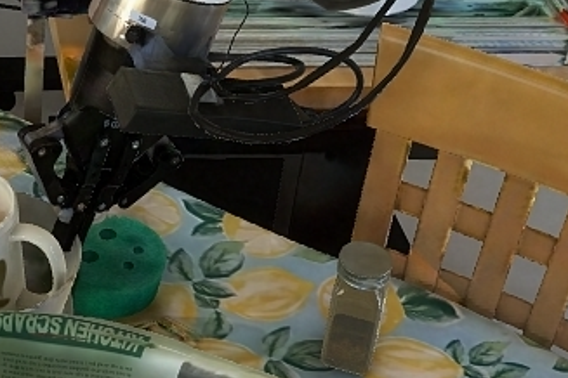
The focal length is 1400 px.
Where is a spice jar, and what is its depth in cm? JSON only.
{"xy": [353, 338], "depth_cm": 111.2}
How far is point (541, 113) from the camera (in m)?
1.18
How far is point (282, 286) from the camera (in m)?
1.21
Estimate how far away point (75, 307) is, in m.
1.15
